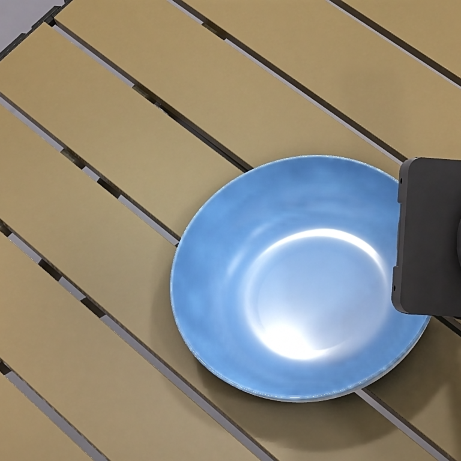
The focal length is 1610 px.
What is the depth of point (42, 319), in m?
0.84
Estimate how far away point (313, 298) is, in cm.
81.1
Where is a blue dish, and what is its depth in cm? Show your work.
Position in the image: (321, 260)
Endpoints: (265, 164), (323, 400)
Span in pixels = sqrt((323 - 265)^2 + (400 - 164)^2) = 243 px
Physical span: about 12.7 cm
Depth = focal length * physical span / span in pixels = 1610 * 12.7 / 243 = 84.1 cm
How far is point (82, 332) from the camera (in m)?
0.83
